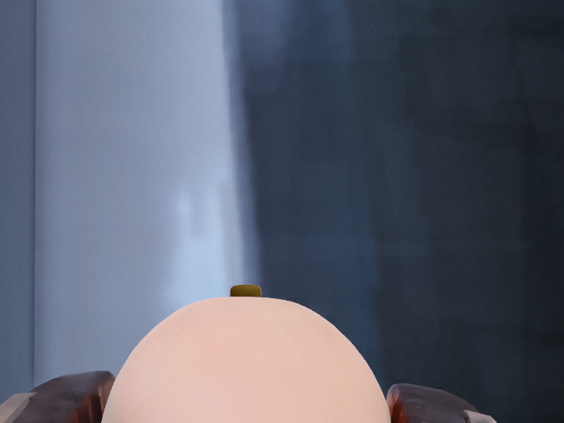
(1) Which object lies further away from the lens, pixel (226,382) or pixel (535,298)?
Solution: pixel (535,298)
(2) What's the depth to pixel (505,99) (m)?
Solution: 0.351 m
(3) Would you say pixel (518,406) lies more than 0.4 m from where the camera is? True or false?
Solution: false
(4) Pixel (103,45) — depth (m)?
Solution: 0.339 m
(5) Tell me the distance from the viewpoint to pixel (34,12). Measure in m.
Solution: 0.337 m
